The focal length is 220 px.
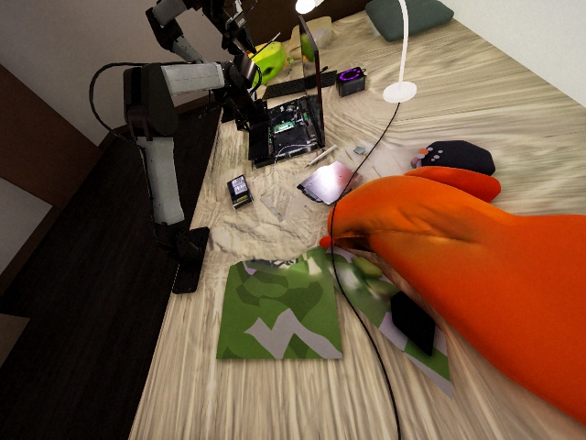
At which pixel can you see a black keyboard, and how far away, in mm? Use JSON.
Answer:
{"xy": [269, 91], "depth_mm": 1066}

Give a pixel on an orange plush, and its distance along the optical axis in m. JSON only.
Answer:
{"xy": [573, 335], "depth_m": 0.295}

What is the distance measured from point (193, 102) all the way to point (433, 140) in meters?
2.525

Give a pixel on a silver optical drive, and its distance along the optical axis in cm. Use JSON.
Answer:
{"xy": [336, 181], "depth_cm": 63.8}

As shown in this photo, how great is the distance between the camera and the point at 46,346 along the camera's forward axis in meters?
1.154

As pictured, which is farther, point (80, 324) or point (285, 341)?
point (80, 324)

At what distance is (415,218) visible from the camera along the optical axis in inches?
17.11

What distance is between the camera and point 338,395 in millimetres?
382

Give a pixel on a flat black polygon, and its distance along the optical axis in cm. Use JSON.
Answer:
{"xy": [423, 335], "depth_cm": 37.9}

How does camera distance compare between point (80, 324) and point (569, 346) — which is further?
point (80, 324)

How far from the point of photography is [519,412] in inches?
12.90

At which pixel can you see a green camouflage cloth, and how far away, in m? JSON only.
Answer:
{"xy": [288, 308], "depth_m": 0.476}

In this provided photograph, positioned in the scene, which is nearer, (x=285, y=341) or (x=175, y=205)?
(x=285, y=341)

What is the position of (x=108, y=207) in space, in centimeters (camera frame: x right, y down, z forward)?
(-158.3, -10.3, 177.2)

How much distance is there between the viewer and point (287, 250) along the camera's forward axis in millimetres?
560

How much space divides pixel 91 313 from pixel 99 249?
19.68 inches

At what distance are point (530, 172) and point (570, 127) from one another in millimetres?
167

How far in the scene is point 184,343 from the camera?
49.1cm

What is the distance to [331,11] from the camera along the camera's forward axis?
135.0 cm

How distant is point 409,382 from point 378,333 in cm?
7.8

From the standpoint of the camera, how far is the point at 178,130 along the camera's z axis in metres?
2.225

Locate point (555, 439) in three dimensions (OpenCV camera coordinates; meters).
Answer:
(0.333, 0.281, 0.309)
